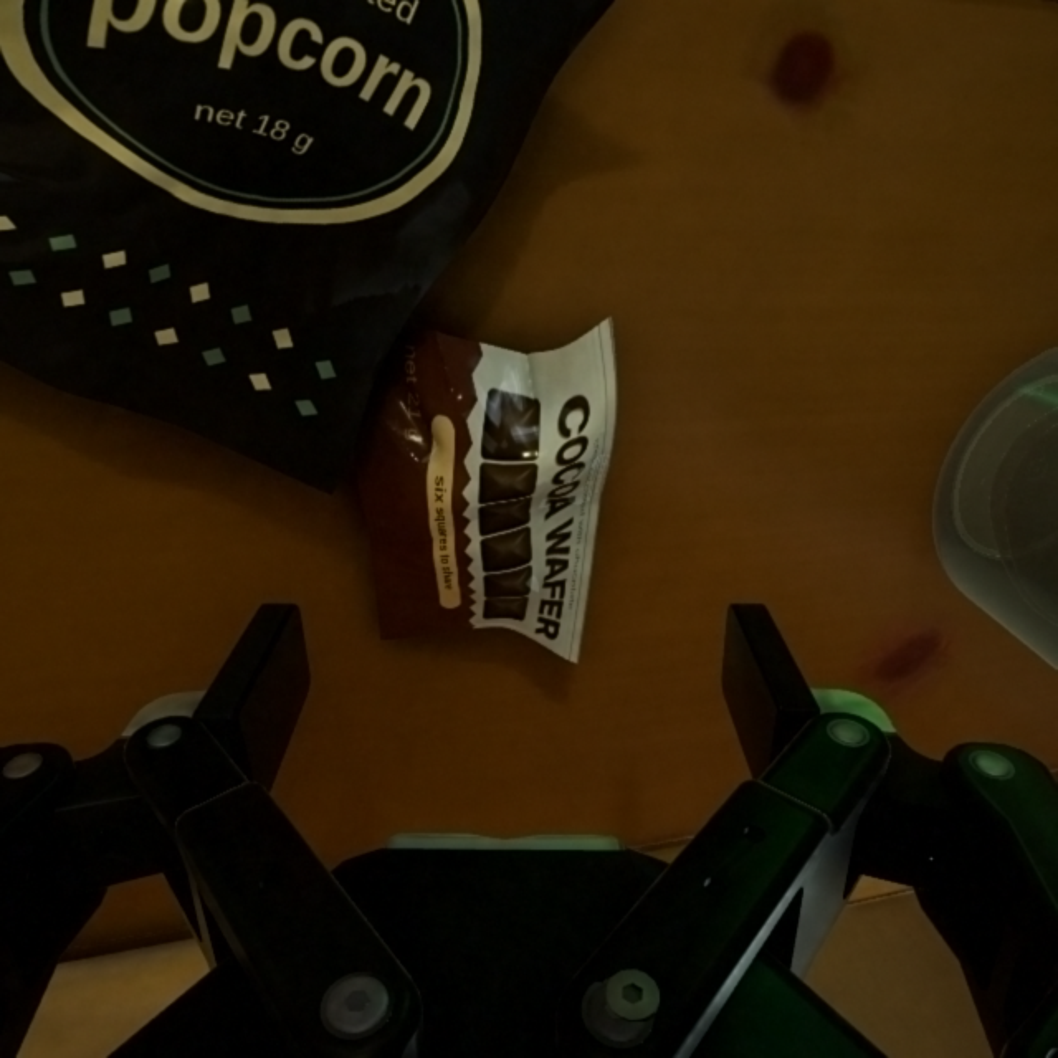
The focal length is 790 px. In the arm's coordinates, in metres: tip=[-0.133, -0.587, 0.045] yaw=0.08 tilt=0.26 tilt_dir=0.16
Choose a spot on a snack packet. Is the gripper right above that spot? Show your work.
Snack packet: at (508, 533)
Where the gripper would land: (473, 523)
Offset right in the image ≈ 0.009 m
Offset up in the image ≈ -0.003 m
Image right, in the arm's axes = (cos(yaw), sin(yaw)) = (cos(0.08), sin(0.08)) = (0.997, 0.080)
Image up, in the arm's axes = (-sin(yaw), cos(yaw)) = (-0.080, 0.997)
Move = offset right · image right + offset up · image up = 0.009 · (0.997, 0.080) + (-0.003) · (-0.080, 0.997) = (0.009, -0.002) m
Goal = tip + move = (-0.133, -0.587) + (0.009, -0.002) = (-0.124, -0.589) m
Length of the move = √(0.009² + (-0.002)²) = 0.009 m
Lined up (within 0.02 m)? 0.009 < 0.02, so yes
